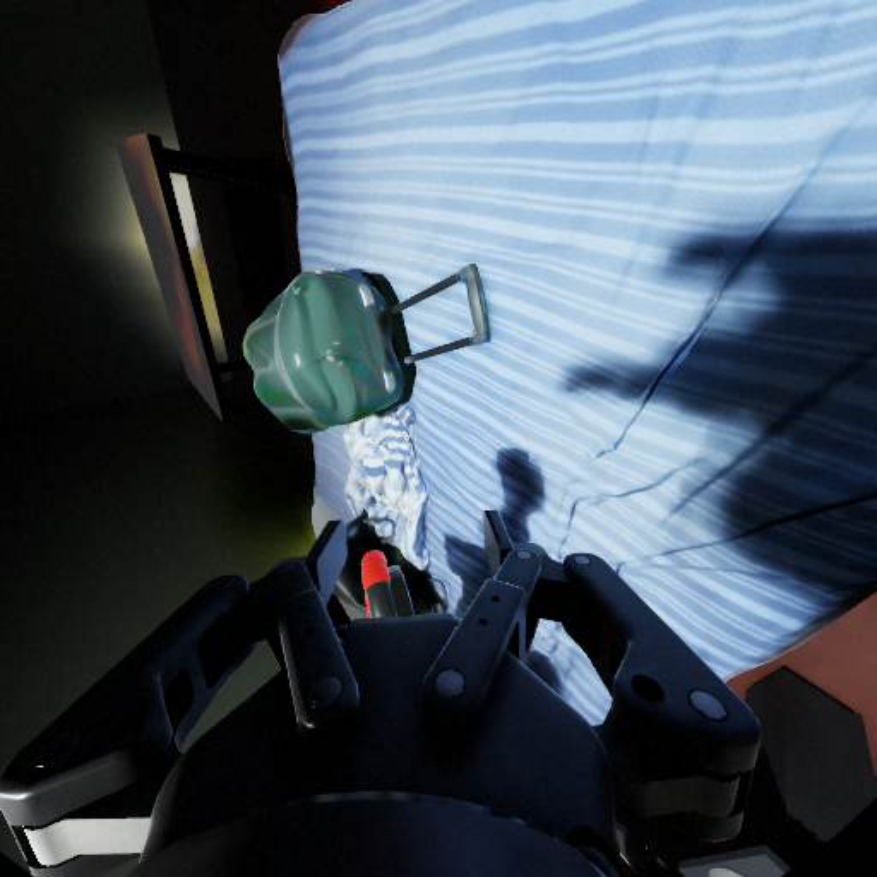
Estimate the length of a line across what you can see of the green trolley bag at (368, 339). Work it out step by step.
Physical span ≈ 29.9 cm
Opposite edges: (351, 275), (389, 412)
Apparent span = √((389 − 351)² + (412 − 275)²) = 142 px
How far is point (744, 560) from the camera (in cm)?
37.0
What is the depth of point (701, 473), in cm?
37.9
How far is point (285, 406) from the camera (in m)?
0.731
